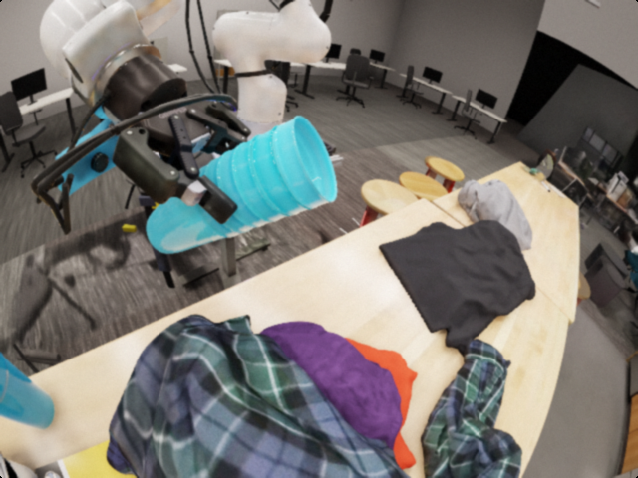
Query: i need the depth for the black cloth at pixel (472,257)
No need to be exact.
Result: About 55 cm from the camera.
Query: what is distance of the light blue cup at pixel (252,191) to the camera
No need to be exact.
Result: Estimated at 19 cm.
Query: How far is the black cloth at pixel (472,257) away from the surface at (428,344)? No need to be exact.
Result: Roughly 24 cm in a straight line.
